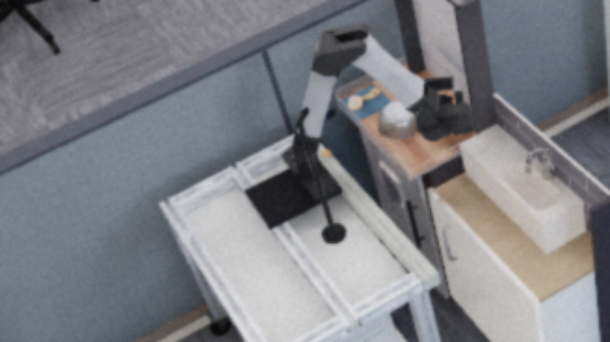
### Guess how far the cupboard door near (473, 277) is from the lens. Give it in metres. Roughly is fine.
2.6 meters

### Is the spot at pixel (397, 131) less than 4 meters away from where the picture was taken? Return a boolean.
true

### What's the distance from my viewpoint to the spot at pixel (337, 326), in metres? Roughly is fine.
2.3 meters

### does the spot at pixel (315, 67) sit further than 4 meters away from the lens
Return a boolean.
false

### i need the depth for the spot at pixel (594, 216)
Give it in metres. Roughly is fine.
2.2 meters

### How far would I have to move to get from the spot at pixel (315, 67) to the cupboard door near (473, 277) in a straight line, in metres? Roughly is fine.
0.7 meters

### Is the spot at pixel (220, 34) nearer to the camera than the spot at pixel (328, 276), or the other way round?
the spot at pixel (328, 276)

### how far is it the spot at pixel (419, 309) to the spot at pixel (328, 276)
Give it in metres. Roughly is fine.
0.2 meters

